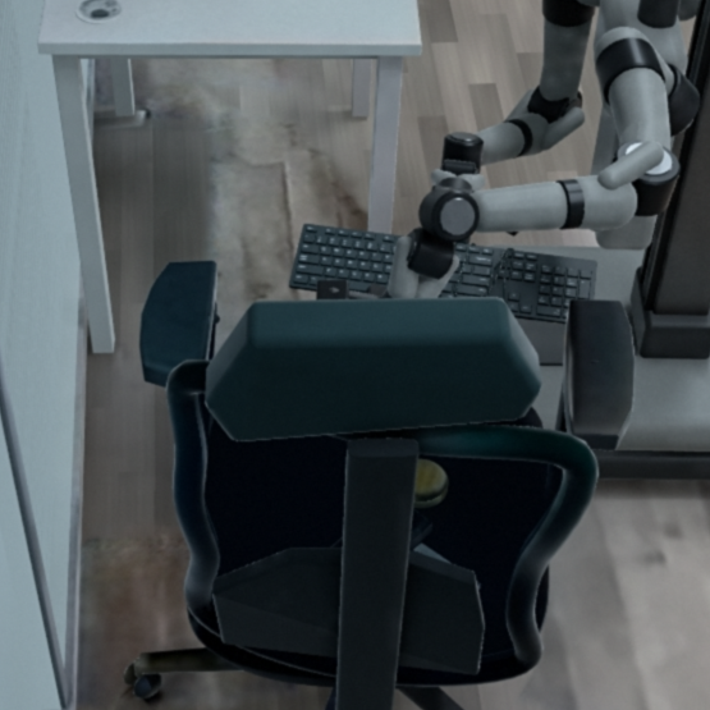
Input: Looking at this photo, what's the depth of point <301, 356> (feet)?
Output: Around 5.2 ft
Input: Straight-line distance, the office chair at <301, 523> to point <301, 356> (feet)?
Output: Around 1.2 ft
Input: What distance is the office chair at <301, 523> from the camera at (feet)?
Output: Around 6.2 ft
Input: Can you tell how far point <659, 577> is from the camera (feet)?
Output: Around 9.2 ft
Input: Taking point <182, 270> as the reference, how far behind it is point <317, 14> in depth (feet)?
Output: Around 1.3 ft
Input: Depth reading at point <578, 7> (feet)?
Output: Around 8.5 ft
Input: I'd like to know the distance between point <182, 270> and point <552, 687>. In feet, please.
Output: Around 3.2 ft
